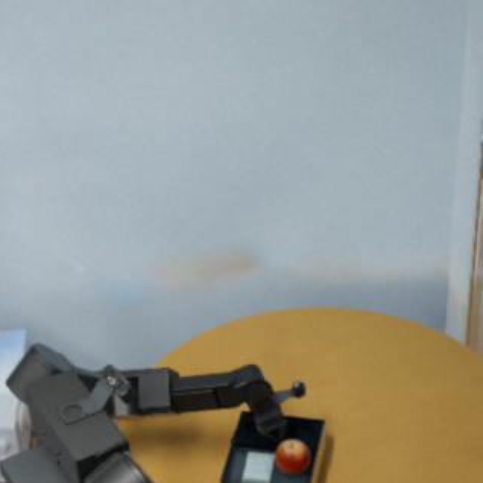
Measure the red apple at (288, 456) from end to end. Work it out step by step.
Real span ≈ 8.3 cm
Edges: (275, 456), (311, 456)
Span in the image = 311 − 275 = 36 px
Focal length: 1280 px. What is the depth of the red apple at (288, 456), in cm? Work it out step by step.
Distance from the camera = focal length × real span ÷ span in the image = 1280 × 8.3 ÷ 36 = 295.1 cm
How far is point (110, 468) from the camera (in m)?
2.431
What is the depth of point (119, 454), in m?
2.473
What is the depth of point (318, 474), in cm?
303.5
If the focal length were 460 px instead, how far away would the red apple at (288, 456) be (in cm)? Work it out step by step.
Distance from the camera = focal length × real span ÷ span in the image = 460 × 8.3 ÷ 36 = 106.1 cm
